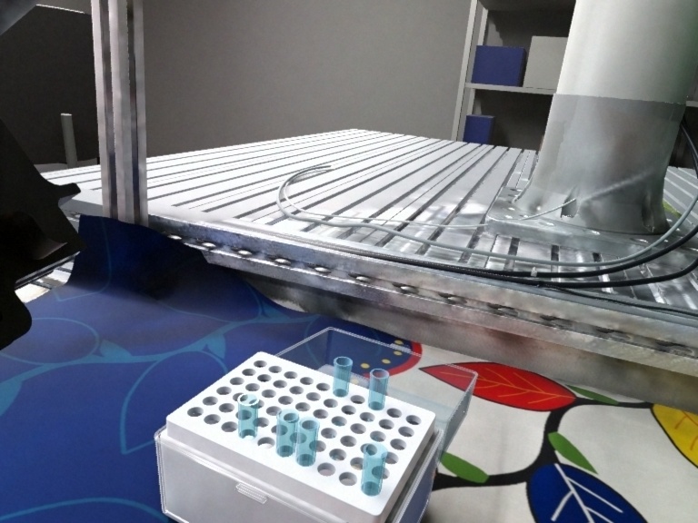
Of point (565, 201) and point (171, 330), the lower depth value goes to point (171, 330).
Comparing point (109, 401) and point (160, 214), the more distant object is point (160, 214).
The camera is separated from point (399, 504) by 213 mm.
Point (616, 446) has a depth from the camera of 340 mm.
Taking depth into account, point (171, 330) and point (109, 401) are 106 mm apart.
Measured in 3D, the distance from point (160, 214) to point (399, 504) is 396 mm.
